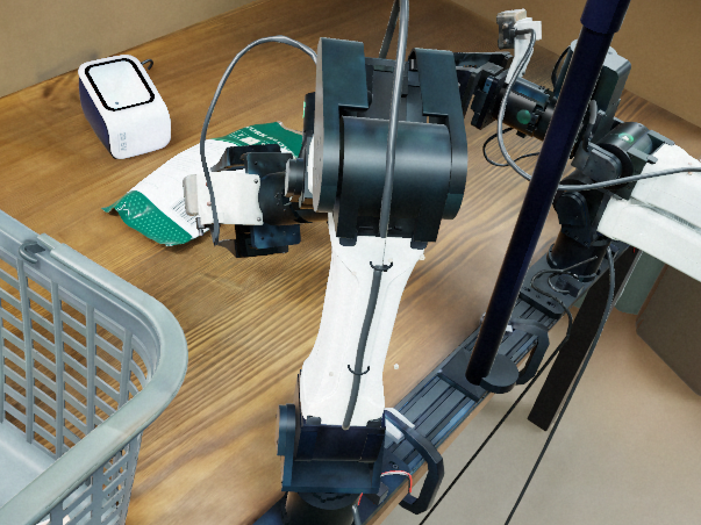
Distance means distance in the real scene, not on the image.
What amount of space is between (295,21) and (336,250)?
1.06m

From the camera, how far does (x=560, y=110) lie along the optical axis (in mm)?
700

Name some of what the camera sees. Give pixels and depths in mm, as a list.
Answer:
- barcode scanner (106, 84): 1185 mm
- grey plastic basket (16, 474): 771 mm

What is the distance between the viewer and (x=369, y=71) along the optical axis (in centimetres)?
58.3

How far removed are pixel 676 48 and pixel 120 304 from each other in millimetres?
1151

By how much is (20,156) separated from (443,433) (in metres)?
0.67

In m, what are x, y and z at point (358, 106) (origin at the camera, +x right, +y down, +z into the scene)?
(0.005, -0.097, 0.535)

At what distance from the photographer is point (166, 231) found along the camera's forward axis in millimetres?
1059

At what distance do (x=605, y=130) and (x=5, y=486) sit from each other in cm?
73.5

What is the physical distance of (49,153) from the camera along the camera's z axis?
1152 millimetres

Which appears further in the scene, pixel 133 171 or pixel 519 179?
pixel 519 179

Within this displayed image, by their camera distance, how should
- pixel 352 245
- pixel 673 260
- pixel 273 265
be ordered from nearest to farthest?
pixel 352 245, pixel 673 260, pixel 273 265

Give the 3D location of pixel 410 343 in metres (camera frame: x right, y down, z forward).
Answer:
(0.070, 0.094, 0.999)

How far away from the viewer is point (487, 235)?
117.0 centimetres

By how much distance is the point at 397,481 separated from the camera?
81.5cm

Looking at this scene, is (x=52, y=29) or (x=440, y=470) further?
(x=52, y=29)

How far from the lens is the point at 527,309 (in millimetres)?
1044

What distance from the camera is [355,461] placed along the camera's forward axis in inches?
29.05
